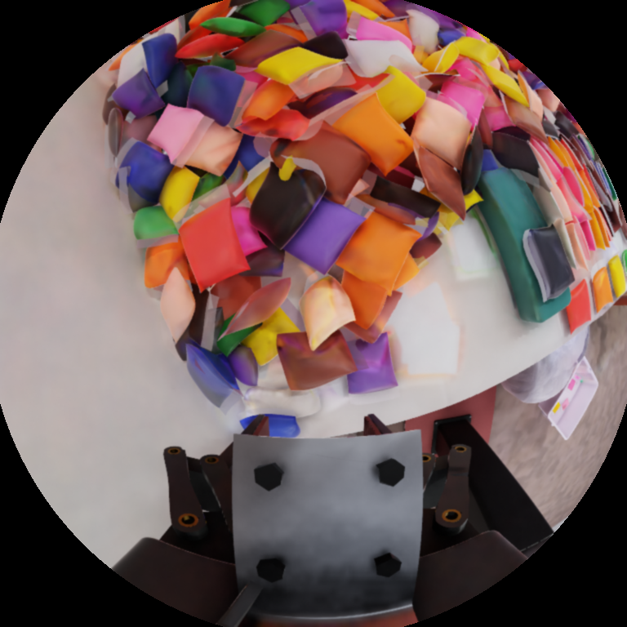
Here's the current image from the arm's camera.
Q: How deep is the point at (315, 410) relative to the fingertips, in the gripper's pointing direction?
A: 58 millimetres
Q: Work out how much the end effector should move sideways and vertically to point at the peach bag seen at (321, 308).
A: Right by 4 millimetres, up by 94 millimetres
Q: How much does the wrist need to advance for the fingertips to be even with the peach bag seen at (321, 308)?
A: 21 millimetres
Q: hand lined up w/ the point at (306, 360) to within 30 millimetres? Yes or no?
A: No
Q: what sideways move puts the gripper in line with the point at (325, 357)?
A: Right by 8 millimetres
Q: how much further does the gripper need to advance to be level with the point at (306, 360)
A: 23 millimetres
Q: Question for the scene: gripper goes 42 millimetres ahead in its facing direction — is the point at (325, 357) still beyond it? Yes or no?
A: No
